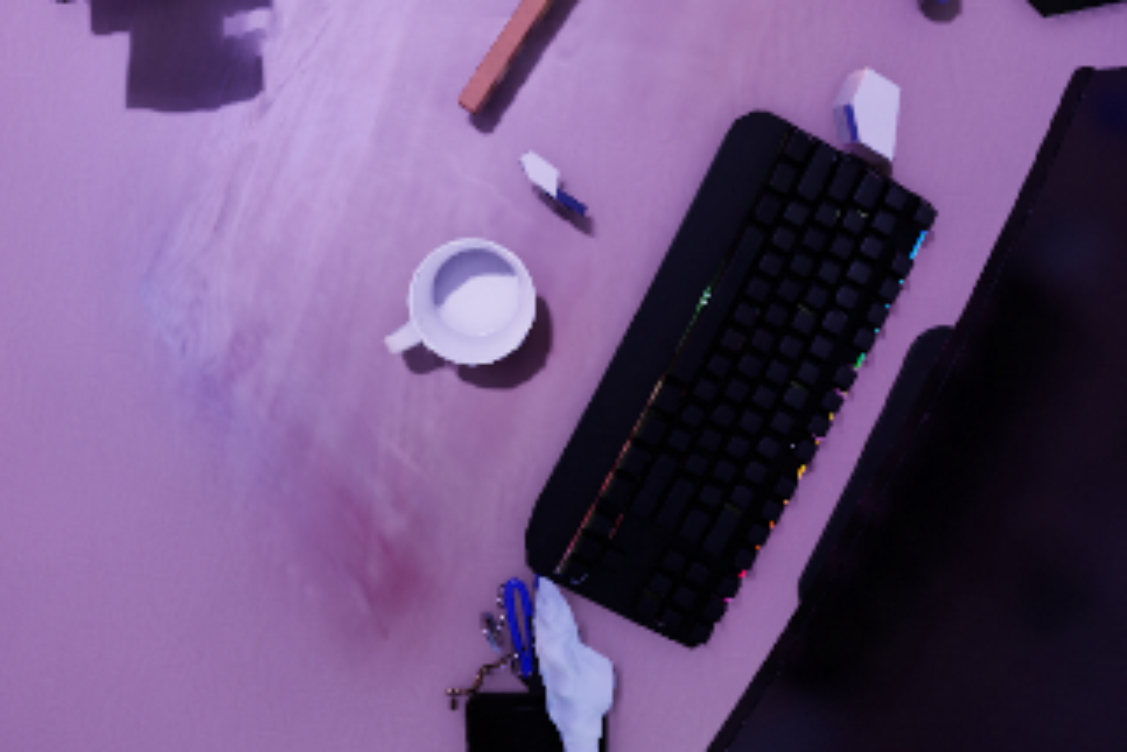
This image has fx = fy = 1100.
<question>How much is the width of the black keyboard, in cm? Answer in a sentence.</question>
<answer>The estimated width of the black keyboard is 15.7 cm.</answer>
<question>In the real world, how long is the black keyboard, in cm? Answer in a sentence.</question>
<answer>At full length, the black keyboard measures close to 35.5 cm.</answer>
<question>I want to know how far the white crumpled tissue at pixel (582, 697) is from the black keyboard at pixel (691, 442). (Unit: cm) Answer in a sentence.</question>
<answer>The black keyboard at pixel (691, 442) lies at a distance from the white crumpled tissue at pixel (582, 697) of about 19.5 cm.</answer>
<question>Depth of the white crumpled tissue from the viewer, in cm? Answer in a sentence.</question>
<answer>The camera sees the white crumpled tissue at a depth of 73.6 cm.</answer>
